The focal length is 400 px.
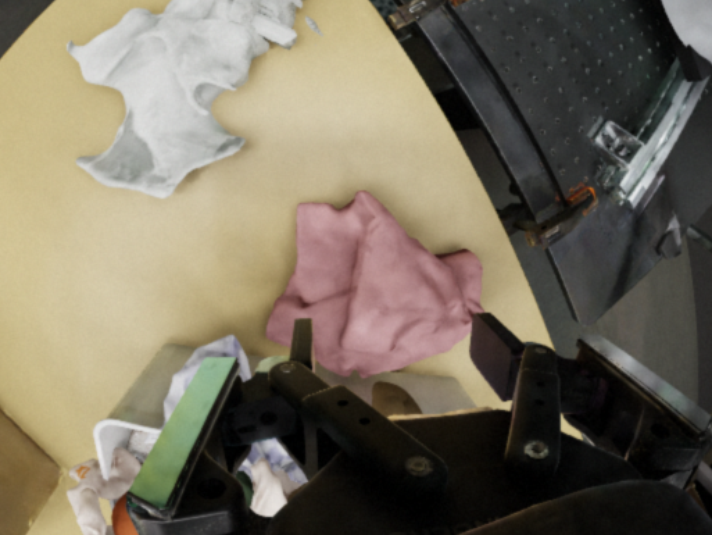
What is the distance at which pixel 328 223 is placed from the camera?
380 millimetres

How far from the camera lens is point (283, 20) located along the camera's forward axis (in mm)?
322

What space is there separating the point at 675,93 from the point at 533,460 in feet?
1.709

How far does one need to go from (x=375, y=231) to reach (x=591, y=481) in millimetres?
301

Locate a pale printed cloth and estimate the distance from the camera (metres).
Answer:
(92,521), 0.217 metres

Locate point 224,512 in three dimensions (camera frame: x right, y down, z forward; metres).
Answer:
(-0.024, 0.046, 0.062)

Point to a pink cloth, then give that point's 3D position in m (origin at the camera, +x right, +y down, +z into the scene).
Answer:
(415, 302), at (0.052, 0.030, 0.344)

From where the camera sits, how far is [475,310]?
1.299 ft

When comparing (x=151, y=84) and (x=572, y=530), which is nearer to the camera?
(x=572, y=530)

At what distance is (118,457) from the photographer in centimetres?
28.7

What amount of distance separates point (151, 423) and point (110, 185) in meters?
0.222

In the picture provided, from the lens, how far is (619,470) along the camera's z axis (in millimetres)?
68

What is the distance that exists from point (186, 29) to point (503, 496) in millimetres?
391

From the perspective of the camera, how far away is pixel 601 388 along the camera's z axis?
0.391 ft

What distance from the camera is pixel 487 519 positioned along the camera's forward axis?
62 millimetres

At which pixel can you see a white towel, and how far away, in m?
(208,57), 0.299 m

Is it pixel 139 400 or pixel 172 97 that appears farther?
pixel 172 97

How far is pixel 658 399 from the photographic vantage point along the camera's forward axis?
8.3 cm

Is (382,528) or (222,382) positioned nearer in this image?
(382,528)

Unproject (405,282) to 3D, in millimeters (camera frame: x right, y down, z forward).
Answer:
(43, 13, 345)
